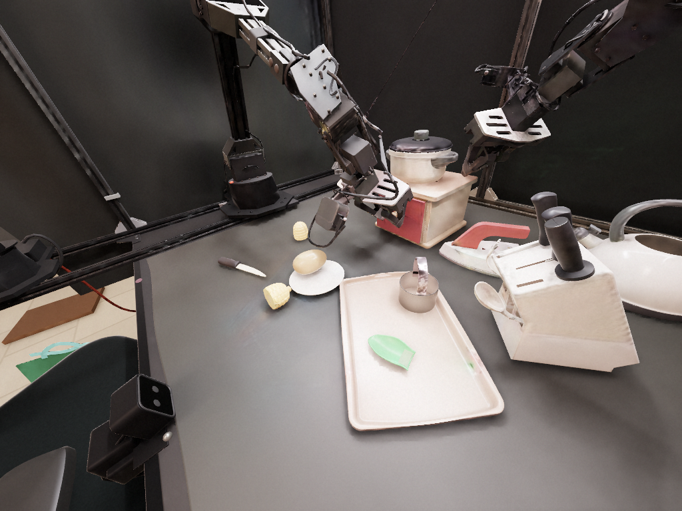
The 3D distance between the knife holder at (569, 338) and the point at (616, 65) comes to 318 millimetres.
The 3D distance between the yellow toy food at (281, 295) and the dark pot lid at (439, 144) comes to 378 millimetres.
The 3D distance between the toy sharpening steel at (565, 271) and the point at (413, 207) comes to 260 millimetres.
